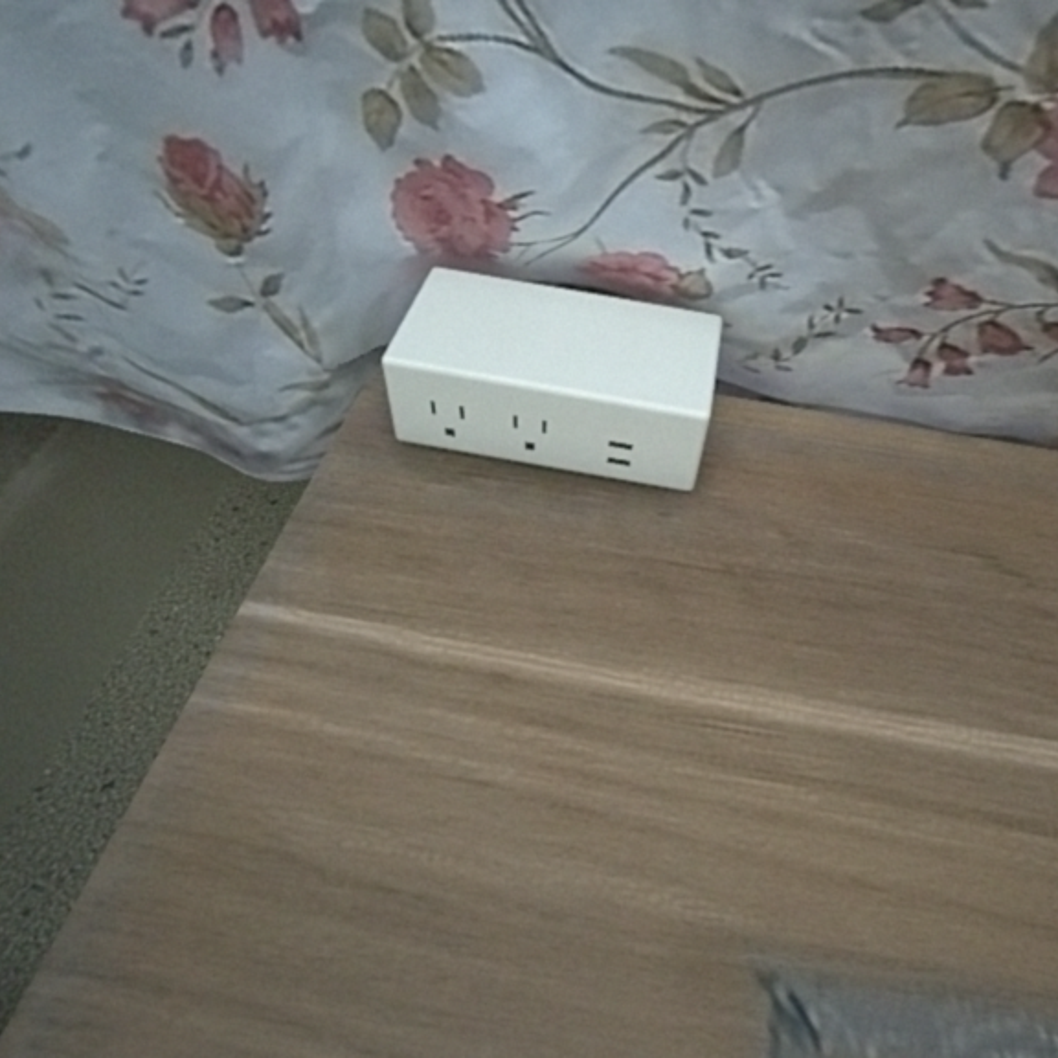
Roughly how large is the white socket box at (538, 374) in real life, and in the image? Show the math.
Physical span ~ 13.6 cm
Opposite edges: (387, 349), (710, 404)
Span in the image = sqrt((710 - 387)**2 + (404 - 349)**2) = 328 px
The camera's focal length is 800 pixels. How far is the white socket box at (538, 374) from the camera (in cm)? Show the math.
Depth = focal length * physical span / span in the image = 800 * 13.6 / 328 = 33.2 cm
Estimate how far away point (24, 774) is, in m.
1.086
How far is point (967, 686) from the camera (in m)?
0.316
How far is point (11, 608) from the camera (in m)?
1.239
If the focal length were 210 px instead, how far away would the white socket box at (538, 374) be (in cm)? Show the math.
Depth = focal length * physical span / span in the image = 210 * 13.6 / 328 = 8.7 cm
